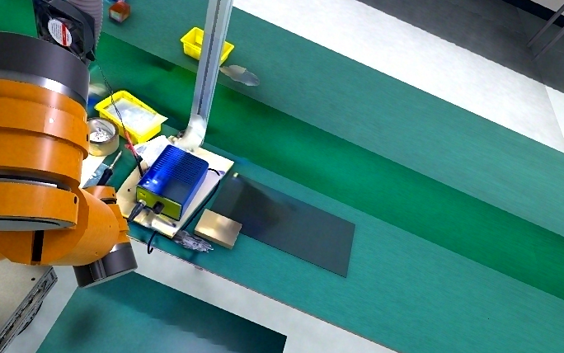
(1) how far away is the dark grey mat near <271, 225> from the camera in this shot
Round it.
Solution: It's about 99 centimeters away.
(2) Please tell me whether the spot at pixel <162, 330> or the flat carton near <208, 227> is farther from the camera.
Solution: I think the spot at pixel <162, 330>.
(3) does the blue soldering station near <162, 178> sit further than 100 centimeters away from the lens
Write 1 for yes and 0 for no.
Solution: 0
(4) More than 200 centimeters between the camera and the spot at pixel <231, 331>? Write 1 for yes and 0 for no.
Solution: 0
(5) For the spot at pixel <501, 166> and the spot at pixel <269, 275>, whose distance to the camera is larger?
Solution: Farther: the spot at pixel <501, 166>
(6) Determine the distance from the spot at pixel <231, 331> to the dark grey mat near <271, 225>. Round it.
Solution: My estimate is 40 centimeters.
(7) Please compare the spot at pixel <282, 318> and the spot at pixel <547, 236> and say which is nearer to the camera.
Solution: That would be the spot at pixel <547, 236>.
